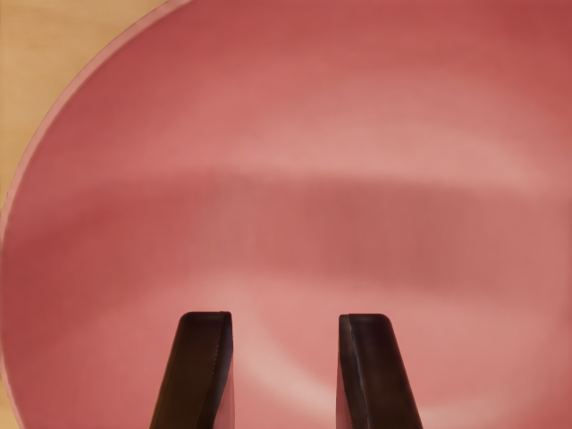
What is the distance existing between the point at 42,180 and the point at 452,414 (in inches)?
5.33

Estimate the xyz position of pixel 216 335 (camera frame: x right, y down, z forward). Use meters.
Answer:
(-0.009, 0.016, 0.089)

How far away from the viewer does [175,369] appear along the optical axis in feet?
0.27

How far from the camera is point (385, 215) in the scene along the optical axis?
0.604 ft

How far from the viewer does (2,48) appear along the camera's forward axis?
195 mm

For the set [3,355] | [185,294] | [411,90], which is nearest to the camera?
[3,355]

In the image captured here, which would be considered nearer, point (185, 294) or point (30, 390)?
point (30, 390)

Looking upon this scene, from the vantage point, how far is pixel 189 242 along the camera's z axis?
7.52 inches

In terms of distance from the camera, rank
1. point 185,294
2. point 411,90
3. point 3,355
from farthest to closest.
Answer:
point 185,294, point 411,90, point 3,355

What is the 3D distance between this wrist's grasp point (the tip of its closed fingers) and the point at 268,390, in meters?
0.11

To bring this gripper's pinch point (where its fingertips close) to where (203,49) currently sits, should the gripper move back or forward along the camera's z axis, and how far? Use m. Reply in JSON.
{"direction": "forward", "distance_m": 0.041}

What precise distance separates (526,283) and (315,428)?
77mm

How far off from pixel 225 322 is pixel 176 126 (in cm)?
8.3

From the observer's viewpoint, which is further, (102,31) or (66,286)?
(102,31)

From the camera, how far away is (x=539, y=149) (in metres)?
0.17

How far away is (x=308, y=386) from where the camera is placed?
0.681ft

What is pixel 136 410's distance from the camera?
0.18m

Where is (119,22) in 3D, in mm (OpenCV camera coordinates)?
(-46, -53, 184)

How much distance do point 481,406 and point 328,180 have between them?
0.267 ft

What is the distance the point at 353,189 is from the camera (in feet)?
0.60

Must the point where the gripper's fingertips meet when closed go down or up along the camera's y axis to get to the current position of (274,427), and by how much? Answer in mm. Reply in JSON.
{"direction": "down", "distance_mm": 42}

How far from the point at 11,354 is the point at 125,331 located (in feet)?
0.12

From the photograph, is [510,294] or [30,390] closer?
[30,390]

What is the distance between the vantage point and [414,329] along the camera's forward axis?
0.20m

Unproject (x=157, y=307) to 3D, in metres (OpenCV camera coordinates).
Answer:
(-0.037, 0.027, 0.191)

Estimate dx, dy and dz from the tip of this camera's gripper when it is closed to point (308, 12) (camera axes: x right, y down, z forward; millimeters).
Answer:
(5, -66, 40)

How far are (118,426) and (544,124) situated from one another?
0.13 metres
